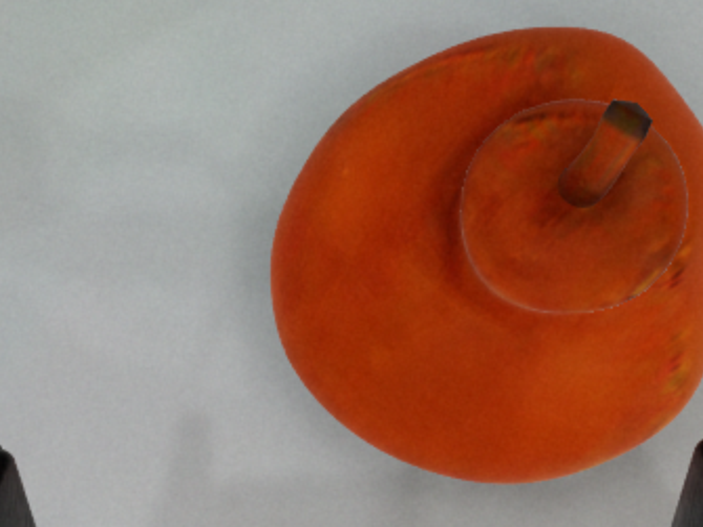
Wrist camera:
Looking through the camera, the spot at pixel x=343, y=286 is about 7 in away.
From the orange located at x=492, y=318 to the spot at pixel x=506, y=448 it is 1 in.
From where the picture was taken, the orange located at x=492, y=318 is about 6 in away.
